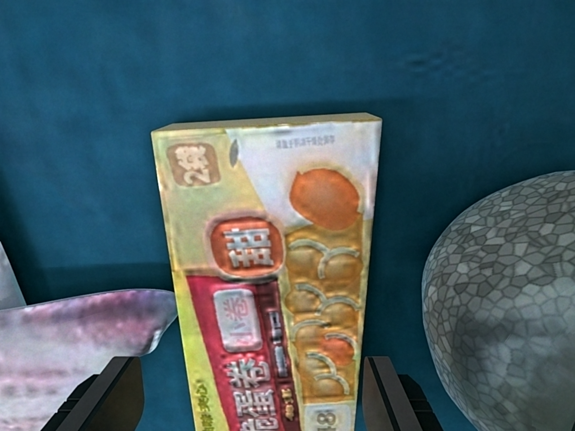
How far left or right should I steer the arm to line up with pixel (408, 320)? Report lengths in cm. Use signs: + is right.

7

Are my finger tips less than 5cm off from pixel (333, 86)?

No

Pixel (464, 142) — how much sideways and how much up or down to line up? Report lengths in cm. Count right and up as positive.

[8, 7]

